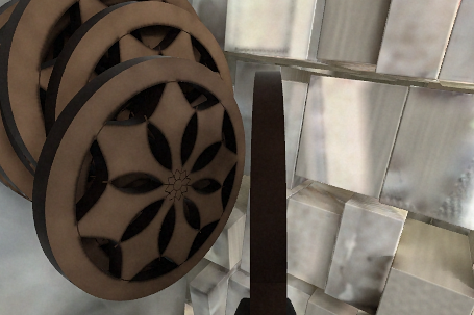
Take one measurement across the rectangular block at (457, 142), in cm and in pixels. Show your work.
Real size ≈ 8.0 cm
Opposite edges: (435, 219), (472, 93)
Size in pixels = √((472 - 435)² + (219 - 93)²) = 131 px
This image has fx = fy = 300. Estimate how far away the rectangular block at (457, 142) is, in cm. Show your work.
Distance from the camera = focal length · real size / size in pixels = 300 · 8.0 / 131 = 18.3 cm
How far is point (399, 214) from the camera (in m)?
0.213
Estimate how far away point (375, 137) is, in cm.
20.7
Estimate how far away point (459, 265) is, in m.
0.208
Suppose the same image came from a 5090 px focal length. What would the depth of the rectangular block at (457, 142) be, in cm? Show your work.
Distance from the camera = focal length · real size / size in pixels = 5090 · 8.0 / 131 = 310.8 cm
